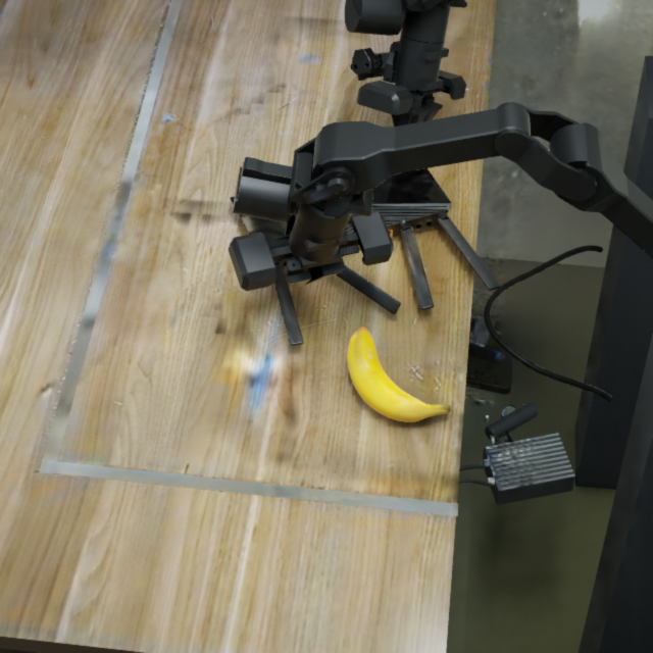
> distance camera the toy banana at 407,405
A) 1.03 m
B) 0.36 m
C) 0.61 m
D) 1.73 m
D
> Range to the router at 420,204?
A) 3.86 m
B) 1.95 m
B
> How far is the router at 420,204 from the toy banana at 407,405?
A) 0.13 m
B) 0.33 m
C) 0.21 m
B
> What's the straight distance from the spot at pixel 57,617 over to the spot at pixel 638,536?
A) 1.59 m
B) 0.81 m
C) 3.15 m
B
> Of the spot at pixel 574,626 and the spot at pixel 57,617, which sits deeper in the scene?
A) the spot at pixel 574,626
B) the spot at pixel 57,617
A
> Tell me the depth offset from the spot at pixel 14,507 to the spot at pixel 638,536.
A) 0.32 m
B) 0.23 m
A
